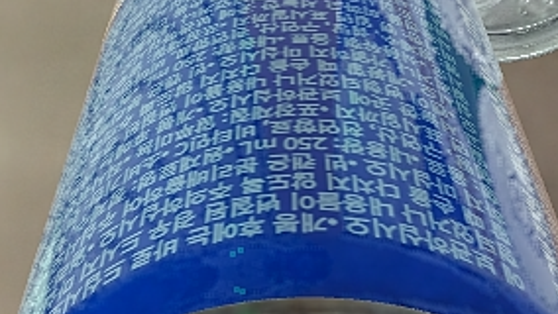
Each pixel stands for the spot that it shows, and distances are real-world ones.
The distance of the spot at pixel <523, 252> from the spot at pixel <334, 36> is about 35mm.
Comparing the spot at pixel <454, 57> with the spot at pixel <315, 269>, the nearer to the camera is the spot at pixel <315, 269>.
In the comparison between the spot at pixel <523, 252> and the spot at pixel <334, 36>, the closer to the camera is the spot at pixel <523, 252>.
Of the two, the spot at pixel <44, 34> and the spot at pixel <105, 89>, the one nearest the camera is the spot at pixel <105, 89>.
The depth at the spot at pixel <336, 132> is 111mm.
